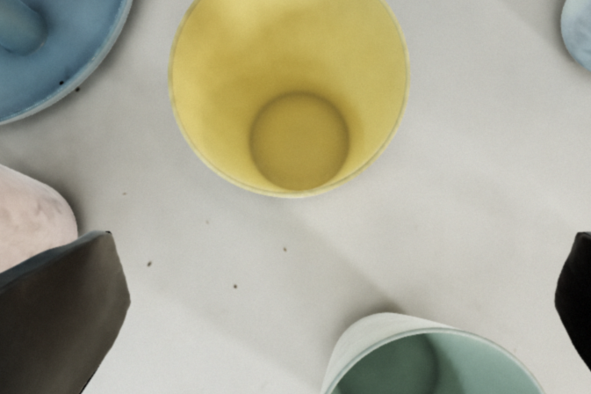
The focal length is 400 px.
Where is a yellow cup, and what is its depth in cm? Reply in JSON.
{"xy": [300, 54], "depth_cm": 17.5}
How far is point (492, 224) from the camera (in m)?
0.206
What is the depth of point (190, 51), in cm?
13.2
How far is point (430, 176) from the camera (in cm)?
20.6
